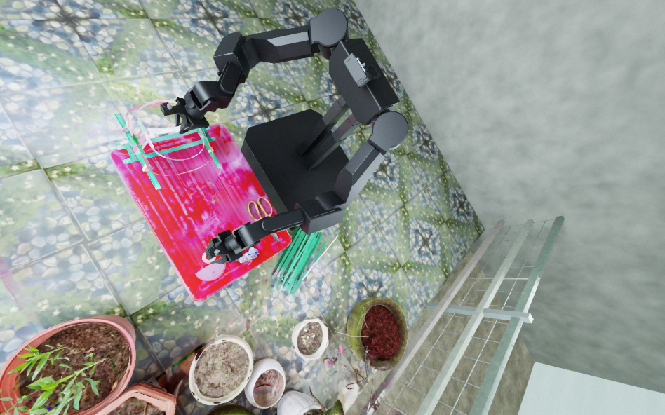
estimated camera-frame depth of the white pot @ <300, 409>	1088 mm
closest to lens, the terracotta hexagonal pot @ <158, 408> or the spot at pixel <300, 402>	the terracotta hexagonal pot @ <158, 408>
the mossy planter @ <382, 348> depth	1479 mm
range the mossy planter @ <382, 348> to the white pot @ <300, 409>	605 mm
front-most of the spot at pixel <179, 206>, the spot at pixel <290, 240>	the spot at pixel <179, 206>
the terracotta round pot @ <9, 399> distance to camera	635 mm
